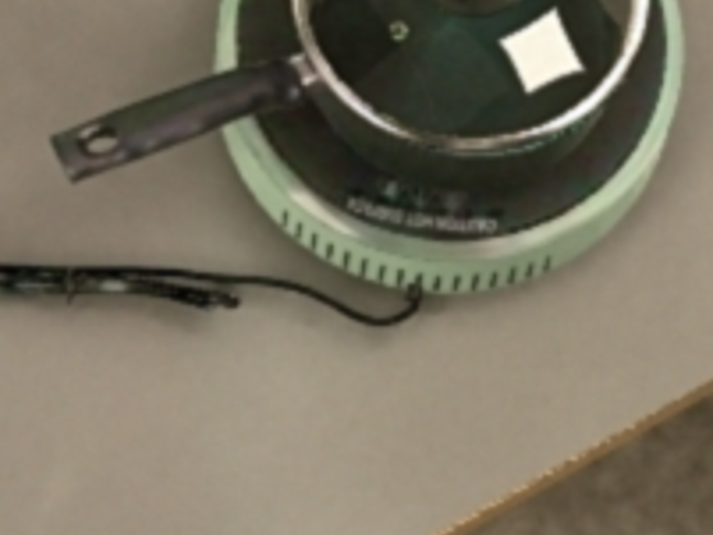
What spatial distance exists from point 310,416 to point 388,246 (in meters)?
0.113

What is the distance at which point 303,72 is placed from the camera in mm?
1372

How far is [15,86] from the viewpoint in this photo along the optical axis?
1518mm

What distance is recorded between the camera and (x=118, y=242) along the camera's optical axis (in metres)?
1.491

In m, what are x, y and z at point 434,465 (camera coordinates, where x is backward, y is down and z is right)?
(-1.458, 0.113, 0.044)

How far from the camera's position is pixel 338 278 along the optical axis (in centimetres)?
149.1

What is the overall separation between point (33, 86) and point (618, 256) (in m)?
0.362

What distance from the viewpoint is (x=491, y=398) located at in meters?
1.472

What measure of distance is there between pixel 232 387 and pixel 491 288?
16.0 centimetres

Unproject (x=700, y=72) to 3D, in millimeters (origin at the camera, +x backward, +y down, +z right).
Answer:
(-1542, -118, 208)

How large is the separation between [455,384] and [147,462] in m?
0.182

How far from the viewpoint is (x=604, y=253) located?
4.931 ft

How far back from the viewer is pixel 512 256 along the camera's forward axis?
4.702 feet

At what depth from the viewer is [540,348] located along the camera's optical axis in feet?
4.865
